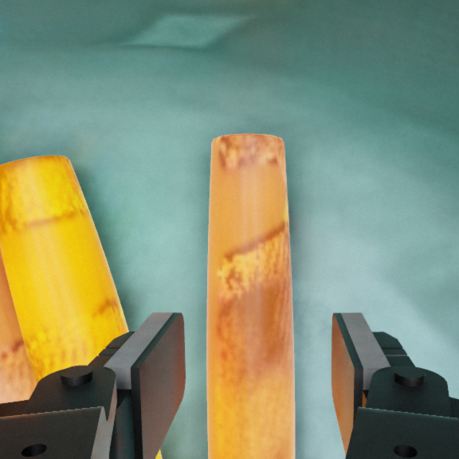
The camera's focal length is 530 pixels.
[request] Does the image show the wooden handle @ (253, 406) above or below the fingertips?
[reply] below
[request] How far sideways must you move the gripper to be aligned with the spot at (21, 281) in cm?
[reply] left: 6.9 cm
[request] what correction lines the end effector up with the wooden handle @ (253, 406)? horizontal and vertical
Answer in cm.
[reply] left: 0.2 cm / down: 2.4 cm
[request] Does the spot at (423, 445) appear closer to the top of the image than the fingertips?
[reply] no
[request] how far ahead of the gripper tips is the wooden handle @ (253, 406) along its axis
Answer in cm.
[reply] 2.5 cm
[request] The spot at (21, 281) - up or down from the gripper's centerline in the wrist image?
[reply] up
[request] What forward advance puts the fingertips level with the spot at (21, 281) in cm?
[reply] 2.7 cm
